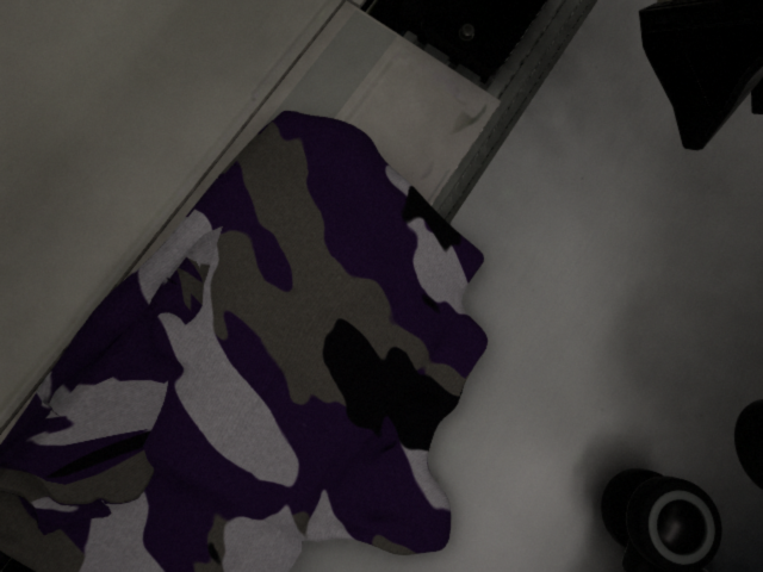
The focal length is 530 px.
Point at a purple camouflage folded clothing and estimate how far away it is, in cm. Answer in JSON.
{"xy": [243, 408], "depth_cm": 29.0}
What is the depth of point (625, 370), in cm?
39.4
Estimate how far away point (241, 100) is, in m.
0.39
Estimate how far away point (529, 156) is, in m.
0.42
